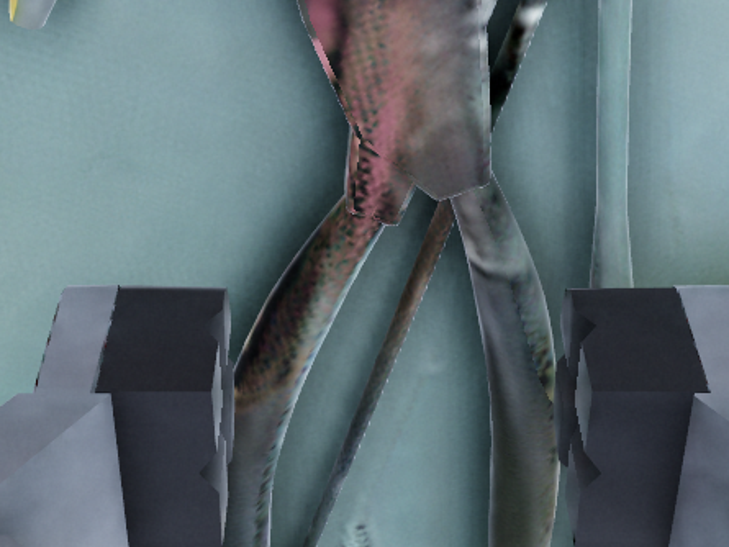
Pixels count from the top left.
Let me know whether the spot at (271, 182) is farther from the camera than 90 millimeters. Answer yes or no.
yes
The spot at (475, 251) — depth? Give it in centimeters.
18.8 centimeters
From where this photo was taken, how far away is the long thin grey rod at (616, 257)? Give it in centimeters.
19.4 centimeters
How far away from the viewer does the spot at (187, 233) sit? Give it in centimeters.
19.5 centimeters
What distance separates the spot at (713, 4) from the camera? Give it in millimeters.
182 millimeters
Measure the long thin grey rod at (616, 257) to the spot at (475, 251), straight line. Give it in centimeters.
2.0 centimeters
